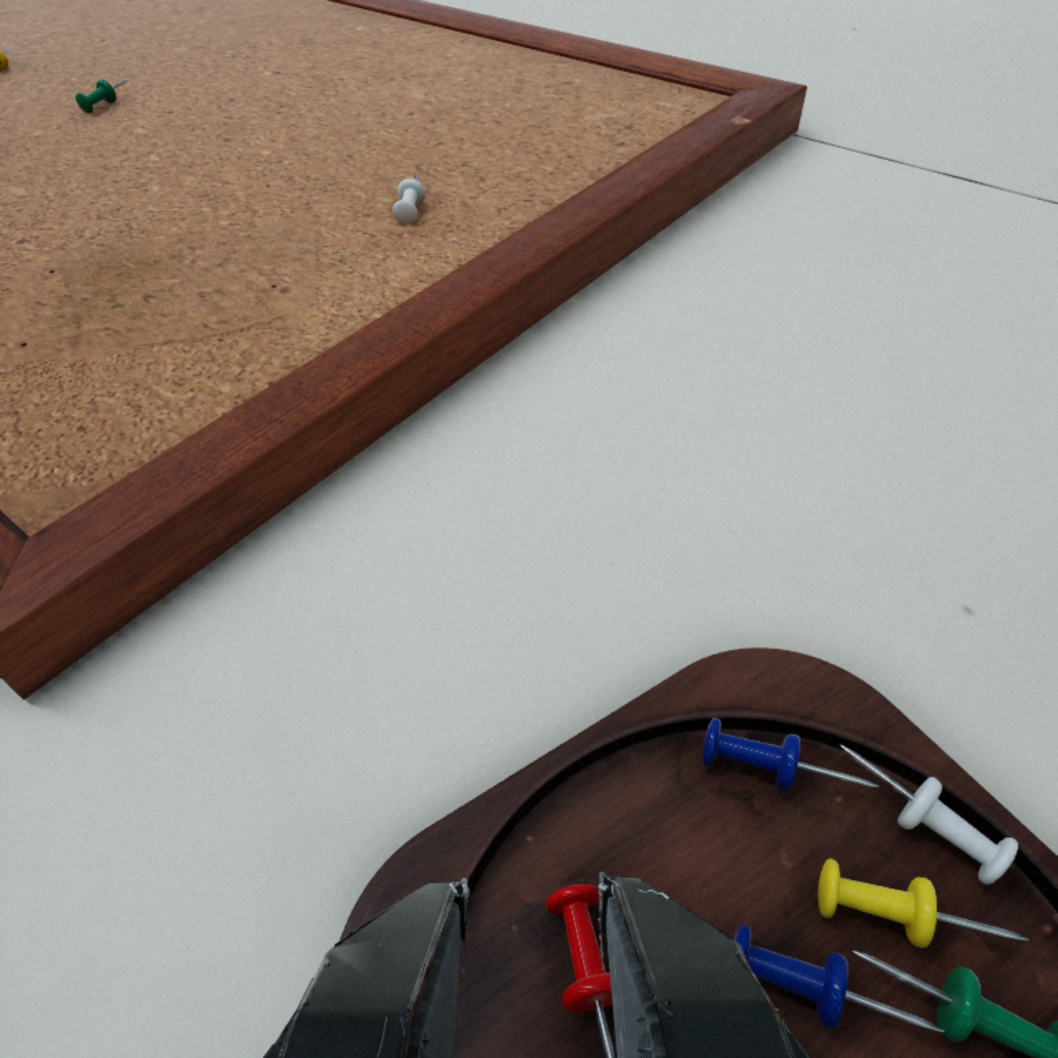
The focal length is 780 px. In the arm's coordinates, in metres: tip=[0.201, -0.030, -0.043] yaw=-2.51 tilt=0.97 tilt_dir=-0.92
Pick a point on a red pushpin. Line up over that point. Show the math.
Red pushpin: at (595, 988)
Going straight down, the gripper lands at: (538, 967)
Offset right in the picture ≈ 0.006 m
Offset up in the picture ≈ -0.003 m
Picture right, in the arm's axes = (cos(yaw), sin(yaw)) = (cos(-2.51), sin(-2.51)) = (-0.807, -0.590)
Picture up, in the arm's axes = (-sin(yaw), cos(yaw)) = (0.590, -0.807)
Move = offset right · picture right + offset up · picture up = 0.006 · (-0.807, -0.590) + (-0.003) · (0.590, -0.807) = (-0.007, -0.001) m
New position = tip + move = (0.201, -0.030) + (-0.007, -0.001) = (0.194, -0.031) m
Length of the move = √((-0.007)² + (-0.001)²) = 0.007 m
Lined up before the move (within 0.02 m)? 0.007 < 0.02, so yes
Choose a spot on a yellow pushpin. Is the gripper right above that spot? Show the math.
Yellow pushpin: at (882, 904)
Going straight down, the gripper lands at: (538, 967)
Offset right in the picture ≈ 0.042 m
Offset up in the picture ≈ 0.005 m
Picture right, in the arm's axes = (cos(yaw), sin(yaw)) = (cos(-2.51), sin(-2.51)) = (-0.807, -0.590)
Picture up, in the arm's axes = (-sin(yaw), cos(yaw)) = (0.590, -0.807)
Move = offset right · picture right + offset up · picture up = 0.042 · (-0.807, -0.590) + 0.005 · (0.590, -0.807) = (-0.031, -0.029) m
New position = tip + move = (0.201, -0.030) + (-0.031, -0.029) = (0.170, -0.059) m
Length of the move = √((-0.031)² + (-0.029)²) = 0.042 m
Lined up (within 0.02 m)? 0.042 ≥ 0.02, so no
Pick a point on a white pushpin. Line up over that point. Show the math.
White pushpin: at (914, 813)
Going straight down, the gripper lands at: (538, 967)
Offset right in the picture ≈ 0.049 m
Offset up in the picture ≈ 0.016 m
Picture right, in the arm's axes = (cos(yaw), sin(yaw)) = (cos(-2.51), sin(-2.51)) = (-0.807, -0.590)
Picture up, in the arm's axes = (-sin(yaw), cos(yaw)) = (0.590, -0.807)
Move = offset right · picture right + offset up · picture up = 0.049 · (-0.807, -0.590) + 0.016 · (0.590, -0.807) = (-0.030, -0.042) m
New position = tip + move = (0.201, -0.030) + (-0.030, -0.042) = (0.171, -0.072) m
Length of the move = √((-0.030)² + (-0.042)²) = 0.052 m
Lined up before the move (within 0.02 m)? 0.052 ≥ 0.02, so no
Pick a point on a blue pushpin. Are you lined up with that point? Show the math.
Blue pushpin: at (785, 763)
Going straight down, the gripper lands at: (538, 967)
Offset right in the picture ≈ 0.034 m
Offset up in the picture ≈ 0.022 m
Picture right, in the arm's axes = (cos(yaw), sin(yaw)) = (cos(-2.51), sin(-2.51)) = (-0.807, -0.590)
Picture up, in the arm's axes = (-sin(yaw), cos(yaw)) = (0.590, -0.807)
Move = offset right · picture right + offset up · picture up = 0.034 · (-0.807, -0.590) + 0.022 · (0.590, -0.807) = (-0.014, -0.038) m
New position = tip + move = (0.201, -0.030) + (-0.014, -0.038) = (0.187, -0.068) m
Length of the move = √((-0.014)² + (-0.038)²) = 0.040 m
Lined up (within 0.02 m)? 0.040 ≥ 0.02, so no
